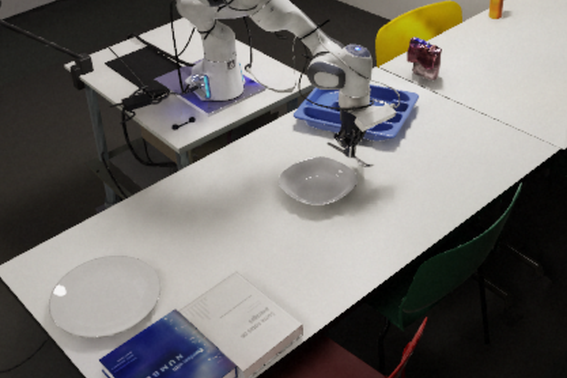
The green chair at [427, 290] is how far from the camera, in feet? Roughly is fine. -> Depth: 7ft.
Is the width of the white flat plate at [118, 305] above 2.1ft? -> No
